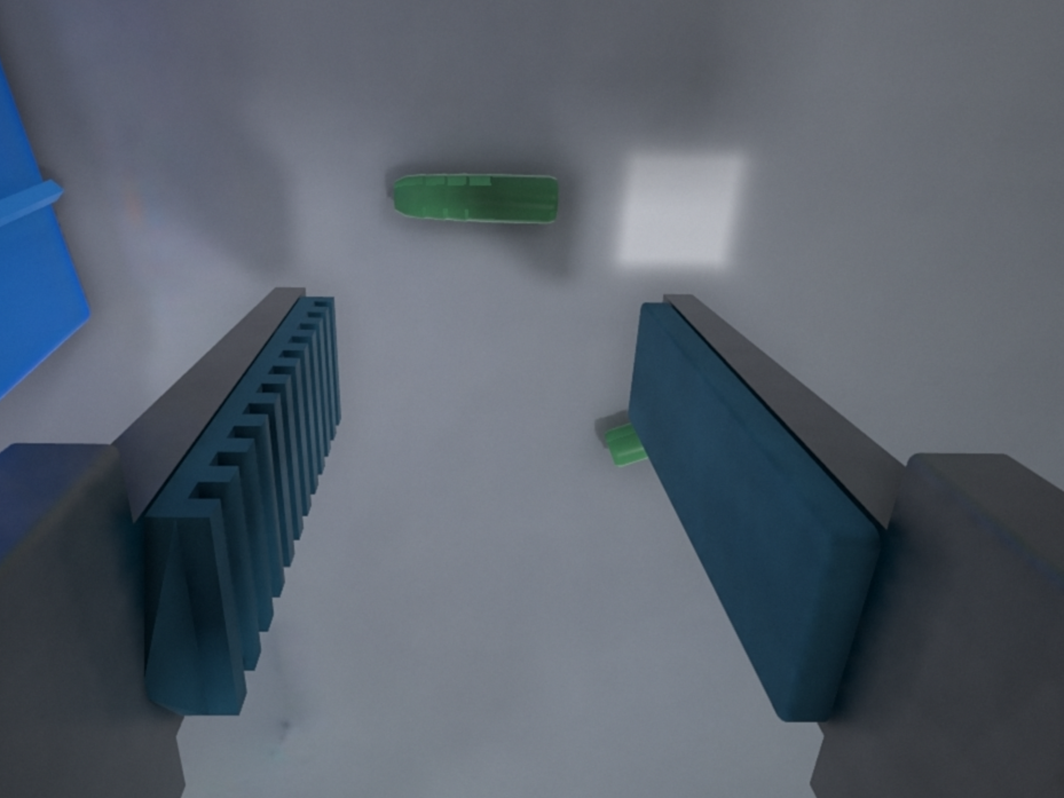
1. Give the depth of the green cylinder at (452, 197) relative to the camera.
103 mm.
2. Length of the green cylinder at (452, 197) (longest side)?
24 mm.
